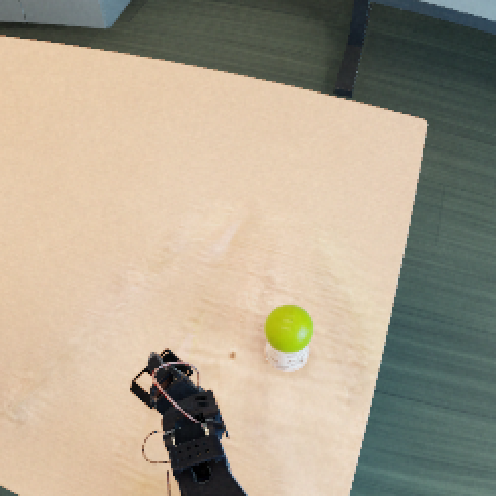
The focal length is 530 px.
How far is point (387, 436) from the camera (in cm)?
137.2
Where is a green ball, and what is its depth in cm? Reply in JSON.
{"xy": [291, 332], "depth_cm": 62.9}
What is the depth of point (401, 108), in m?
2.041
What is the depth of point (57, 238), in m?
0.796
